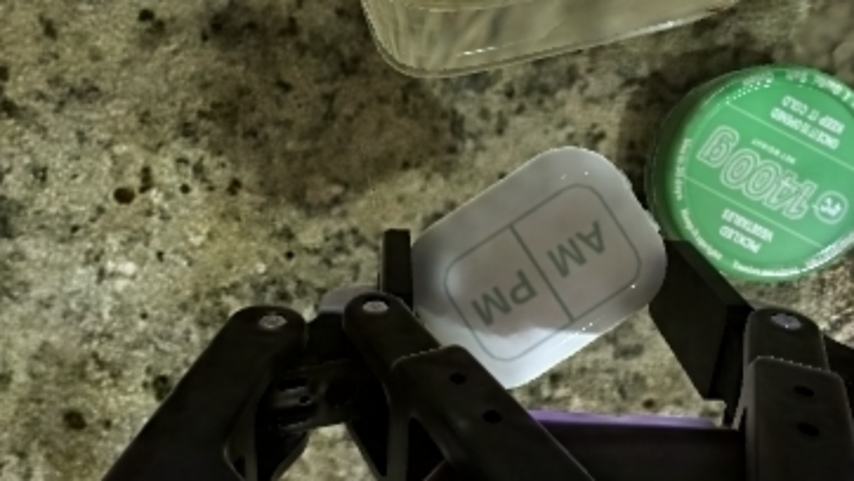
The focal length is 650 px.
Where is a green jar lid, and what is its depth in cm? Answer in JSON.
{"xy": [805, 137], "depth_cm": 20.5}
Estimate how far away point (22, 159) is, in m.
0.232
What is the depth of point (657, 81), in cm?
22.1
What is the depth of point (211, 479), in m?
0.079
